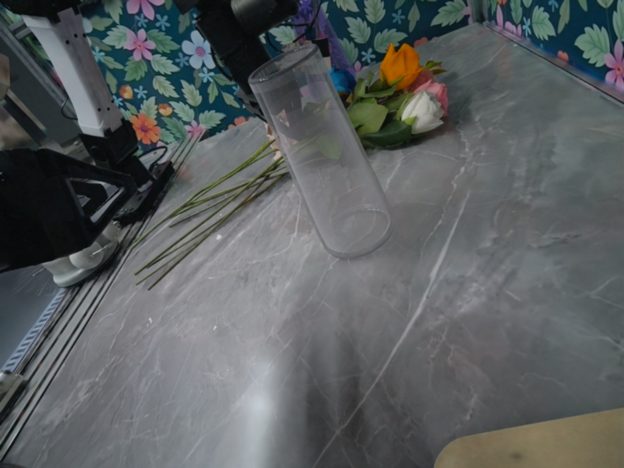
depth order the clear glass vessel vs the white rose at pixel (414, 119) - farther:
white rose
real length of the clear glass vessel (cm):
20.6
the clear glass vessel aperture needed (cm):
7.1
